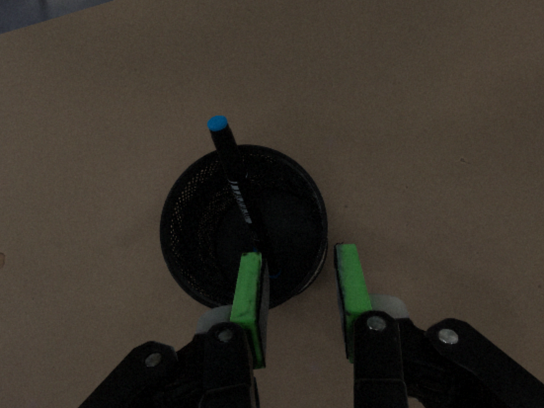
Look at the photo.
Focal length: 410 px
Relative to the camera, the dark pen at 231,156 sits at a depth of 0.192 meters.
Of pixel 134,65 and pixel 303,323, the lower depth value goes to pixel 303,323.
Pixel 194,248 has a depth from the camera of 0.246 meters.
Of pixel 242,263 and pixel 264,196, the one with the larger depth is pixel 264,196.
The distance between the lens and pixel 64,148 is 0.327 meters.
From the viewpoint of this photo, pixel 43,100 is 0.337 meters away.
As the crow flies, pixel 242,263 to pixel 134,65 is 0.247 meters.
